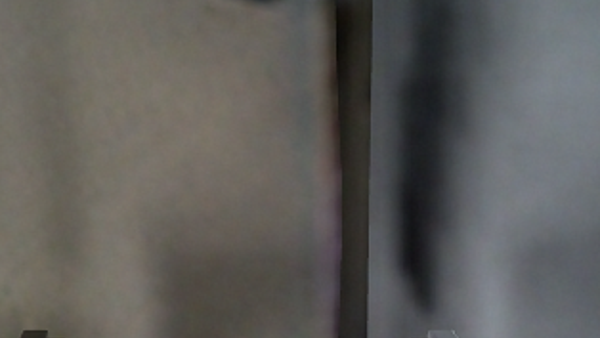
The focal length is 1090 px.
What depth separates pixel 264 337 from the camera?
6.04 inches

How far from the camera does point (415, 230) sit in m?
0.170

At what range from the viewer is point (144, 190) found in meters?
0.158

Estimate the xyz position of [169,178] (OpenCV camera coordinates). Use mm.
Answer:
(-19, 1, 155)

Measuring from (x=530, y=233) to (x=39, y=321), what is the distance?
0.078m

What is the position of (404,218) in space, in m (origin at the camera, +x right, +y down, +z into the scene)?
(0.016, 0.008, 0.170)

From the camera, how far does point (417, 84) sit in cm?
16.4

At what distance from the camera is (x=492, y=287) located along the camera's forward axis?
6.54 inches

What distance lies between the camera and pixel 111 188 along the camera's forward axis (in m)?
0.161

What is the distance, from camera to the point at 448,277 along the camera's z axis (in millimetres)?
169

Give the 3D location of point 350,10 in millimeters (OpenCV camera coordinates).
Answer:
(7, -21, 144)

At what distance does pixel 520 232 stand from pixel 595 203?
12 millimetres

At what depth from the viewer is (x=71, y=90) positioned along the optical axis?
159 millimetres

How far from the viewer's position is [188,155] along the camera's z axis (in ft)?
0.499

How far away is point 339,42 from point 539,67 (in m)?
0.030
